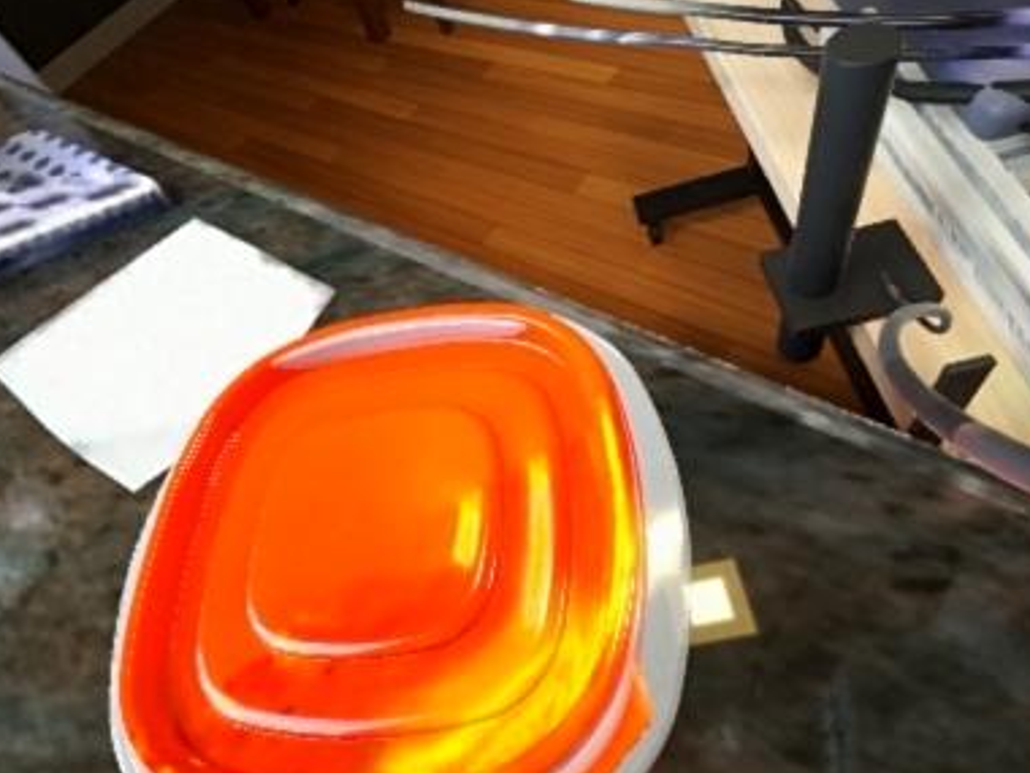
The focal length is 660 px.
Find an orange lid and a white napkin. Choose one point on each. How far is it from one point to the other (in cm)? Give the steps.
Orange lid: pixel (405, 503), depth ≈ 19.3 cm
White napkin: pixel (207, 288), depth ≈ 41.2 cm
Difference in the image plane ≈ 18.8 cm
Depth difference = 41.2 - 19.3 = 21.9 cm
Straight-line distance = √(difference in the image plane² + depth difference²) = √(18.8² + 21.9²) = 28.9 cm
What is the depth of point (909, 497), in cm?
24.9
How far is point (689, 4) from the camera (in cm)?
49.4
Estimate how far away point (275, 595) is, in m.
0.188
